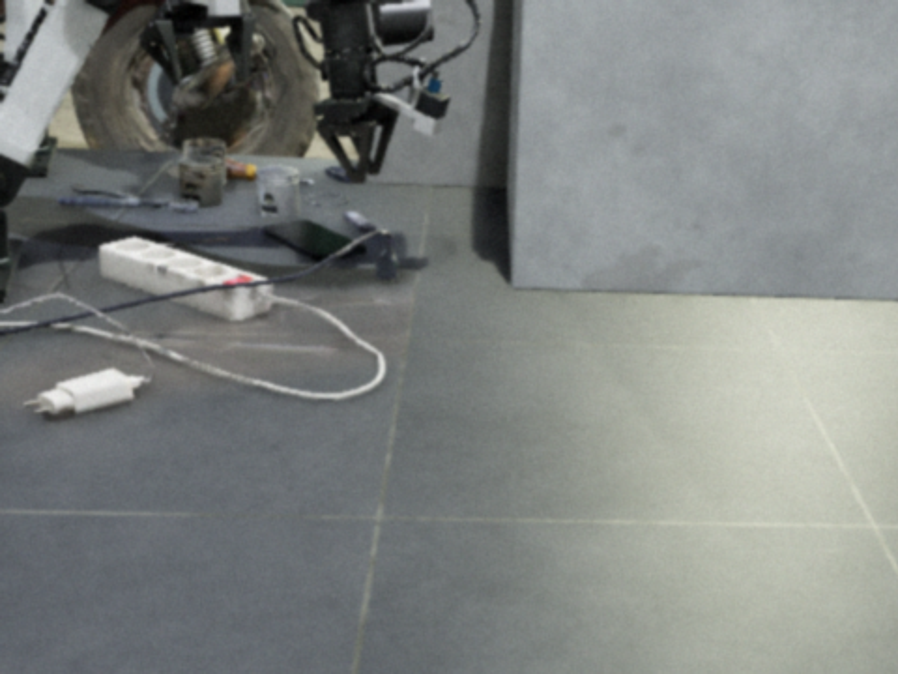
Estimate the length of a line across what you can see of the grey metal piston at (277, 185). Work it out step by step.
Real span ~ 7.3 cm
Edge pixels: (277, 164), (277, 219)
Span in pixels = 219 - 164 = 55 px
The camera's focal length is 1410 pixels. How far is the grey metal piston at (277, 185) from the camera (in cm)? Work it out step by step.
Distance from the camera = focal length * real span / span in pixels = 1410 * 7.3 / 55 = 187.1 cm
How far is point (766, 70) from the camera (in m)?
1.62
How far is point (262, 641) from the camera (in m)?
0.96
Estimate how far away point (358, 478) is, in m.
1.20
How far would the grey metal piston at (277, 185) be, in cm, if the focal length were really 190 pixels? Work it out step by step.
Distance from the camera = focal length * real span / span in pixels = 190 * 7.3 / 55 = 25.2 cm
